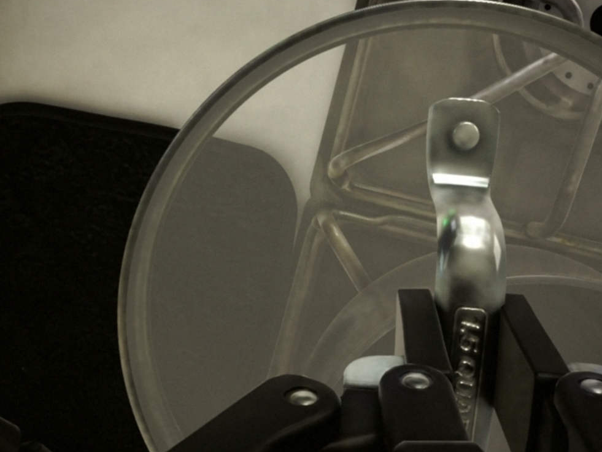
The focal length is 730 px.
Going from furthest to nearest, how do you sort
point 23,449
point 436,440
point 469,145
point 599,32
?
point 599,32, point 469,145, point 23,449, point 436,440

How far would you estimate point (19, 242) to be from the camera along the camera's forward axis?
1.161 ft

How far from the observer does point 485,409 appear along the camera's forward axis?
155 mm

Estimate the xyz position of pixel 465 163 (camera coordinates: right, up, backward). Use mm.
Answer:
(40, 15, -177)

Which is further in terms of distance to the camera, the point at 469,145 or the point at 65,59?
the point at 65,59

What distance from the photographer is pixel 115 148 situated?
1.143ft

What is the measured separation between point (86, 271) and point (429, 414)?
0.277 metres

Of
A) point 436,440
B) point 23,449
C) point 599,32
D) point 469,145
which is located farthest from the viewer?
point 599,32

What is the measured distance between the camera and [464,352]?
0.502 ft

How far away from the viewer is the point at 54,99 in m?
0.353

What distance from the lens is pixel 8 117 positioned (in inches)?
13.69

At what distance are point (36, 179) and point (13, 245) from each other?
0.035 m

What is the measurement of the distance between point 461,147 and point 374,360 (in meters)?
0.063

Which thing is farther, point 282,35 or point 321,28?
point 282,35

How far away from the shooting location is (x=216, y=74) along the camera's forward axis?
0.350 m

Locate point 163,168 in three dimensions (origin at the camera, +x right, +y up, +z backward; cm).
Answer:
(-3.5, 1.5, -18.9)

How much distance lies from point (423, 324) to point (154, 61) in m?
0.246

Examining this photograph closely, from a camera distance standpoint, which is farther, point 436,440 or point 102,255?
point 102,255

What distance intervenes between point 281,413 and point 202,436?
0.50 inches

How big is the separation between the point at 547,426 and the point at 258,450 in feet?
0.172

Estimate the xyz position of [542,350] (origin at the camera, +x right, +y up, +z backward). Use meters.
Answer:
(0.045, -0.023, -0.136)

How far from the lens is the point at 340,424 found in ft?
0.376

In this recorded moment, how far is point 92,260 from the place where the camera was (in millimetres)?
357
